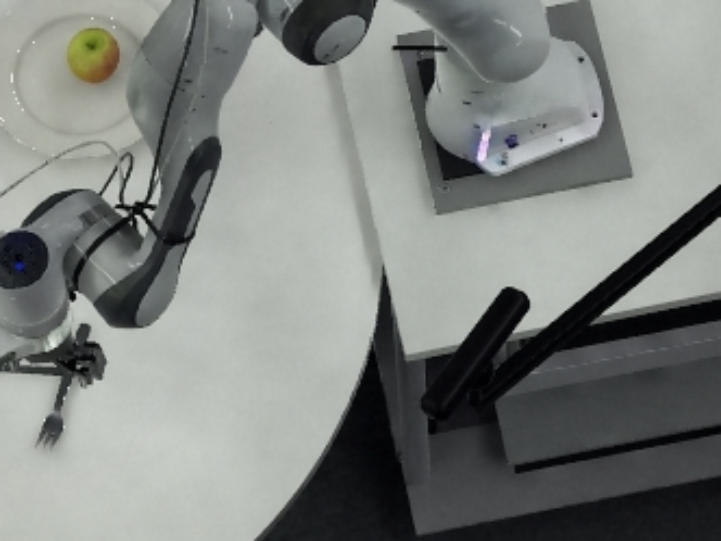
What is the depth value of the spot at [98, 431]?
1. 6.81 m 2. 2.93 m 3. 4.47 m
3
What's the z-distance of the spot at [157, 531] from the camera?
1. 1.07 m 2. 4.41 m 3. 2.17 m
2
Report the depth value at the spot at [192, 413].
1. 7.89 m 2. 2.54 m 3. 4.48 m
3
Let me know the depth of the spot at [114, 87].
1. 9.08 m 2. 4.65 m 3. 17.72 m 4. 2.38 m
2
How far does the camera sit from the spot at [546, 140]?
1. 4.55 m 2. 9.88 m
1
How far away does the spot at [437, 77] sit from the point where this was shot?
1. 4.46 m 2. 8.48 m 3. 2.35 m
1
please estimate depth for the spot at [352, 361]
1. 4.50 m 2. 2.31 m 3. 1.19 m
1
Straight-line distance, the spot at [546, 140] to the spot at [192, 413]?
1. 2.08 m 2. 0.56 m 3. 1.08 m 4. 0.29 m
2
